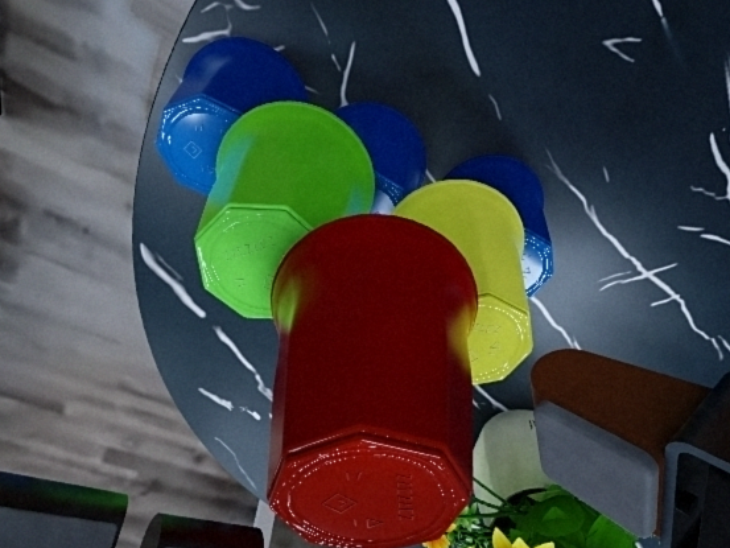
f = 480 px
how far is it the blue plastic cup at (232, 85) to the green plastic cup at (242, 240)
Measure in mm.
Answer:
Approximately 107 millimetres.
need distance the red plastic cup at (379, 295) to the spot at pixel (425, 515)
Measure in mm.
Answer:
Estimated: 57 millimetres.
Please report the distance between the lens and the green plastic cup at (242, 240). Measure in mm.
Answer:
Approximately 163 millimetres.
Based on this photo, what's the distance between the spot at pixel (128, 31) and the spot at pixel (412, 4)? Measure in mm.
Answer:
About 868 millimetres, straight-line.
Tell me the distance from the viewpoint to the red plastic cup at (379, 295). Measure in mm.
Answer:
I'd estimate 129 millimetres.
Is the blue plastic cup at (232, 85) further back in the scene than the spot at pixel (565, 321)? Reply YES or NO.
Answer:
NO
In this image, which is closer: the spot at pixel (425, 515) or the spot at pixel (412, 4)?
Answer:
Looks like the spot at pixel (425, 515).
